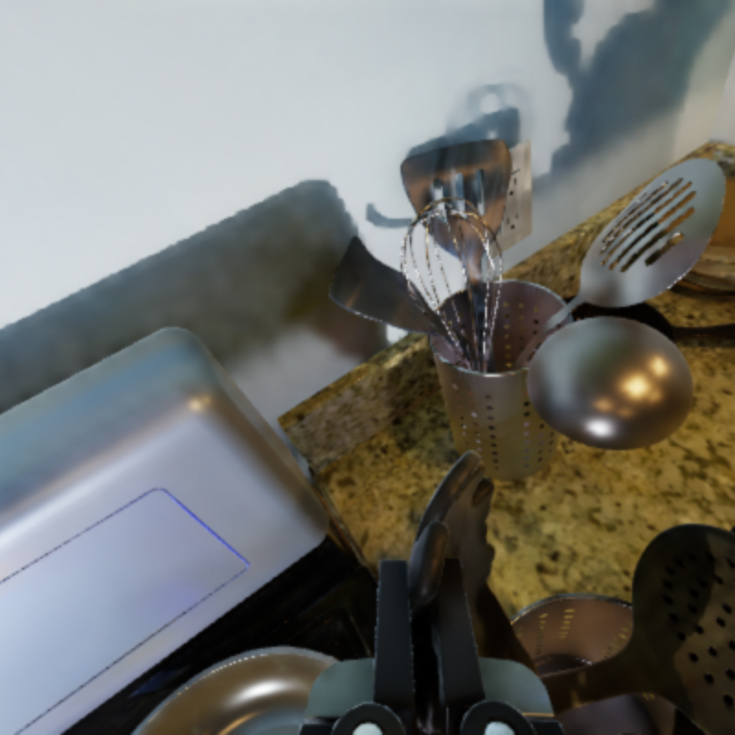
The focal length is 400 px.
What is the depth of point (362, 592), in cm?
38.9
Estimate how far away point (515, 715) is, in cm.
6.4
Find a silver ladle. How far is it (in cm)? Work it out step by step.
Location: (599, 403)
Edges: (610, 316), (610, 450)
Size in pixels = 450 − 316 = 134 px
Actual size ≈ 7.9 cm
Distance from the camera = focal length × actual size / size in pixels = 400 × 7.9 / 134 = 23.6 cm
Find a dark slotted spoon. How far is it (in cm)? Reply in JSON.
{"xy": [699, 612], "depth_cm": 16.4}
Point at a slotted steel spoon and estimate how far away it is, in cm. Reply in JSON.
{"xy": [658, 280], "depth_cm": 24.8}
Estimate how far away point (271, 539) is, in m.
0.280
